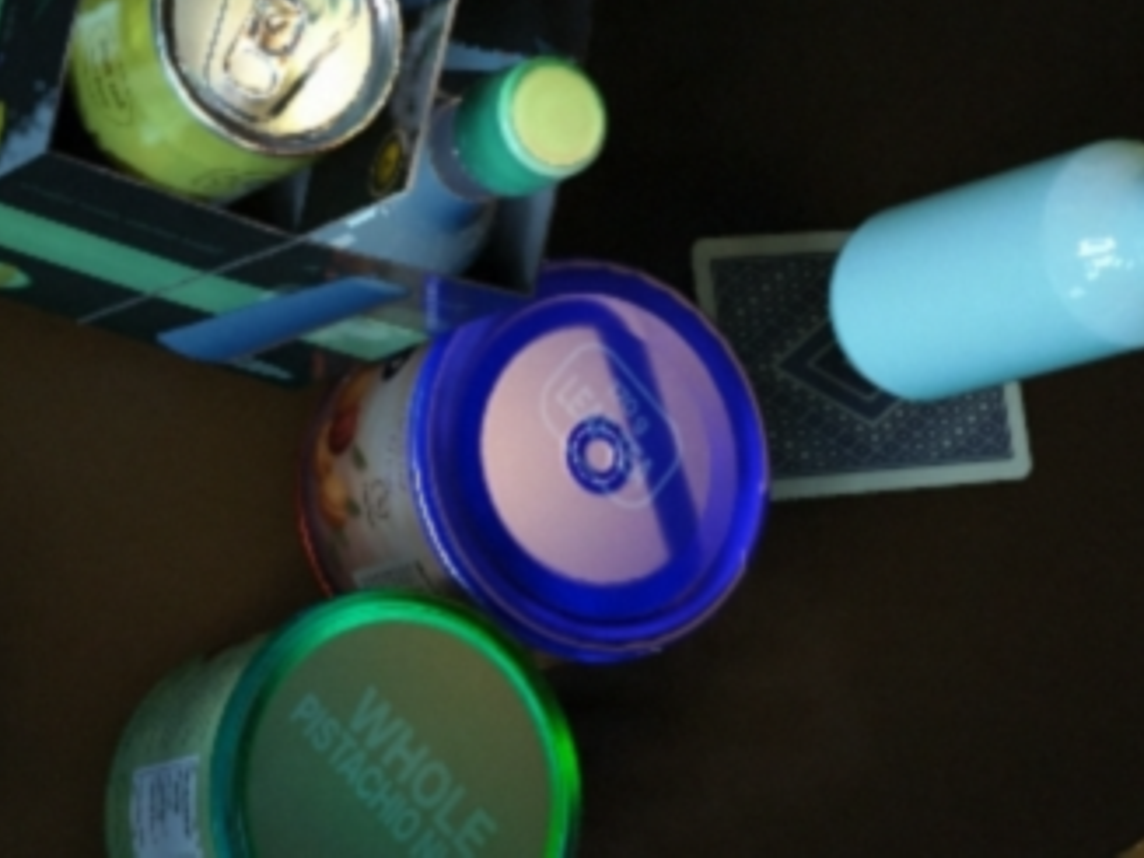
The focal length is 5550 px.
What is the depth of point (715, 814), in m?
1.291
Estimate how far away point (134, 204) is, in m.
1.135
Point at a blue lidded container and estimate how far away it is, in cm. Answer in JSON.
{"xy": [544, 460], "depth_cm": 121.4}
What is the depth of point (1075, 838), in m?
1.342
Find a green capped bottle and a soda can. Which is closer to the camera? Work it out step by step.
Green capped bottle: pixel (932, 313), depth ≈ 128.7 cm
Soda can: pixel (264, 57), depth ≈ 110.2 cm
Depths: 110.2 < 128.7
Closer: soda can
